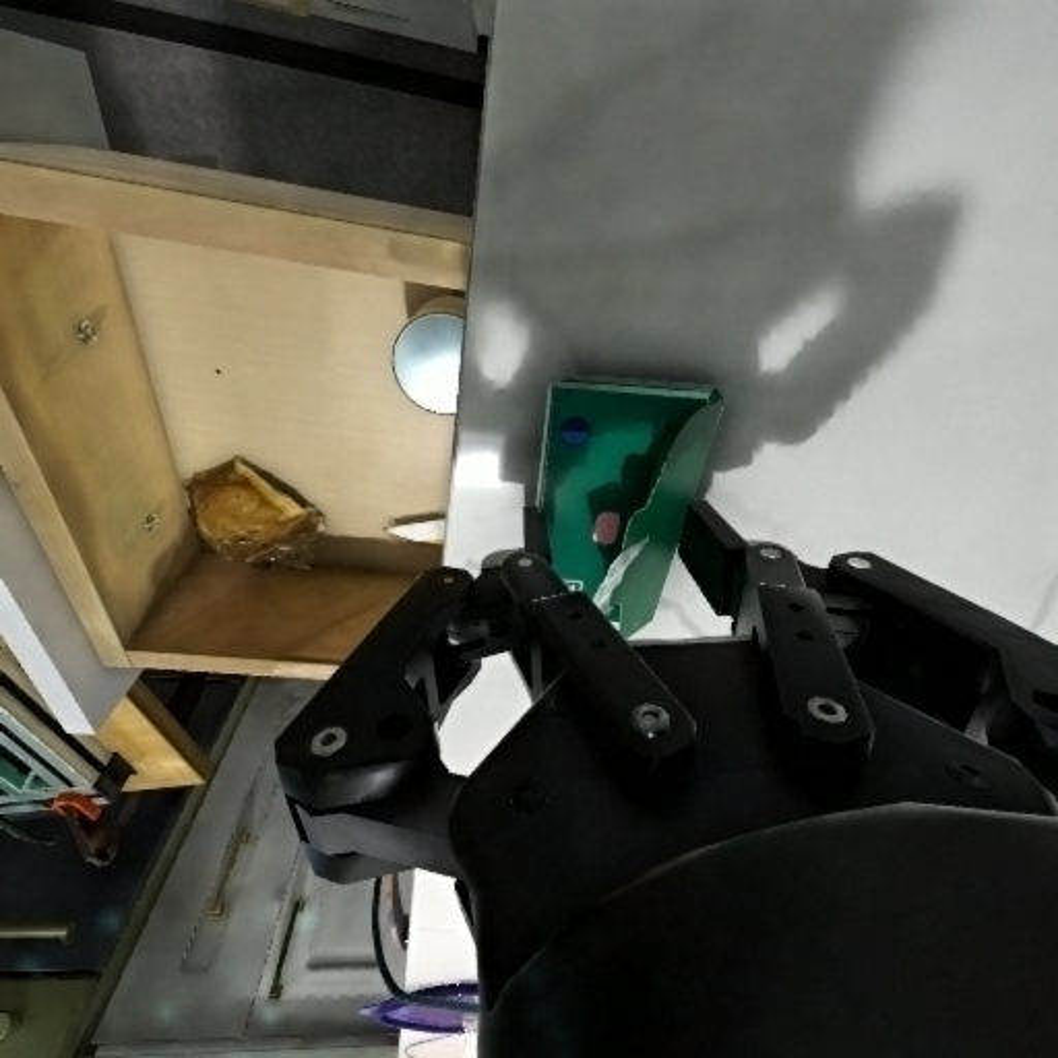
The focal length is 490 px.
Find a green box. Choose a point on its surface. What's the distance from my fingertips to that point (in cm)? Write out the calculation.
Where the fingertips would meet: at (612, 526), depth ≈ 16.9 cm
Green box: at (587, 482), depth ≈ 15.0 cm
Forward = object depth - fingertip depth = 15.0 - 16.9 = -1.9 cm
Right of the fingertips ≈ -1.0 cm
Down from the fingertips ≈ -1.3 cm
Straight-line distance = √(forward² + right² + down²) = √((-1.9)² + (-1.0)² + (-1.3)²) = 2.5 cm
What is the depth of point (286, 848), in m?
1.07
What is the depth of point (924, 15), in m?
0.10
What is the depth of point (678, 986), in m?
0.03
